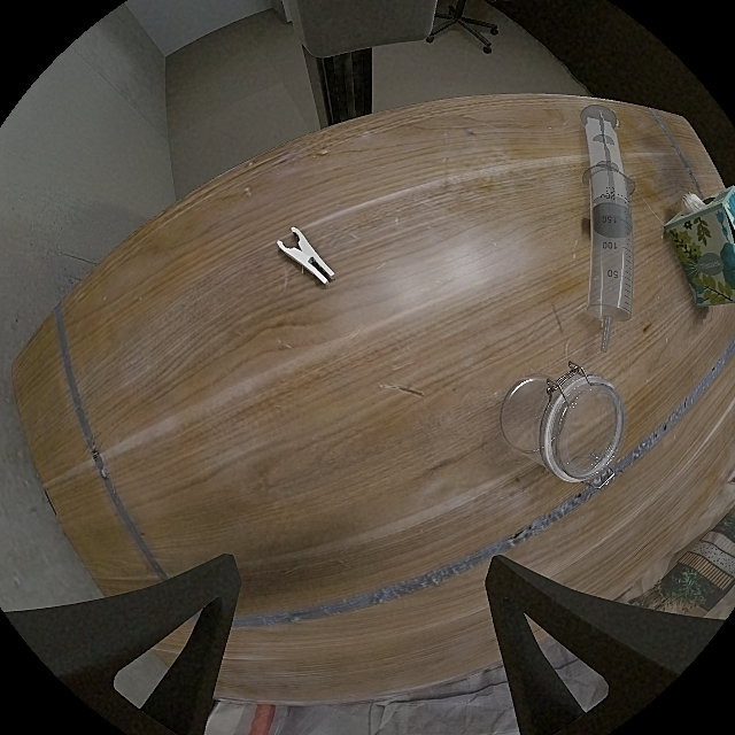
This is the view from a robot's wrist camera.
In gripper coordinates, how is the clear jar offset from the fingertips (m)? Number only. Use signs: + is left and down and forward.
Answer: -0.121, -0.014, 0.098
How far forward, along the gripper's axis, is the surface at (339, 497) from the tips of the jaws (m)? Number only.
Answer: 0.170
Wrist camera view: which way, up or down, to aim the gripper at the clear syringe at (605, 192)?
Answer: up
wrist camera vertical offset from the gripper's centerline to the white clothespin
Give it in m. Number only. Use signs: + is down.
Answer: -0.139
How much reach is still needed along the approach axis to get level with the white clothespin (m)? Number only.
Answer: 0.179
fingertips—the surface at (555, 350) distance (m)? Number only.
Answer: 0.261
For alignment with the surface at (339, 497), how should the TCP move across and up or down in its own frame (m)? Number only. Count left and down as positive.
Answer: 0.024, 0.076
